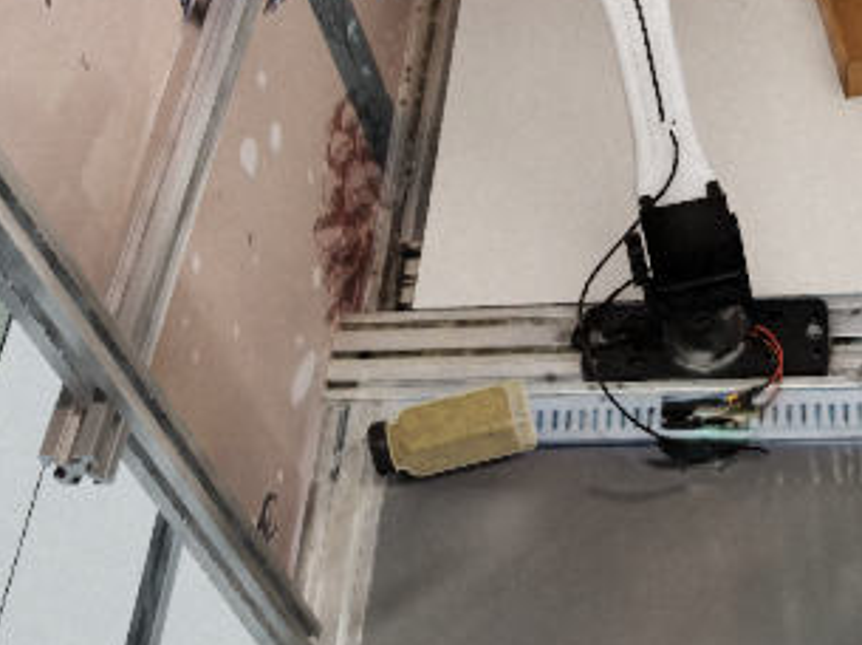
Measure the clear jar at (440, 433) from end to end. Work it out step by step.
Physical size ≈ 11.3 cm
Opposite edges: (390, 446), (530, 411)
Size in the image = √((530 − 390)² + (446 − 411)²) = 144 px
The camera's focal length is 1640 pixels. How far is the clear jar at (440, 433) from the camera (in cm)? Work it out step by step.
Depth = focal length × physical size ÷ size in the image = 1640 × 11.3 ÷ 144 = 128.7 cm
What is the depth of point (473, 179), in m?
1.496
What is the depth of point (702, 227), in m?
1.240
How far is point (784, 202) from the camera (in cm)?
143.0
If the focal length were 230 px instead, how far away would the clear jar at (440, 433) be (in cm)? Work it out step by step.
Depth = focal length × physical size ÷ size in the image = 230 × 11.3 ÷ 144 = 18.0 cm
